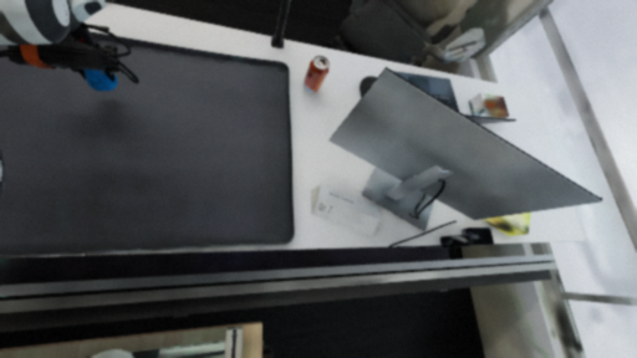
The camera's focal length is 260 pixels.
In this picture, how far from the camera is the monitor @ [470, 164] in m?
~0.604 m.

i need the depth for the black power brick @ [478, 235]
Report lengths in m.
~0.898 m.

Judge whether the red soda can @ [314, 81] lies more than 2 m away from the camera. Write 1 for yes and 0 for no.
0

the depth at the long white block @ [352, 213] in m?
~0.805 m.

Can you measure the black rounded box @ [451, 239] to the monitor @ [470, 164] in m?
~0.347 m.

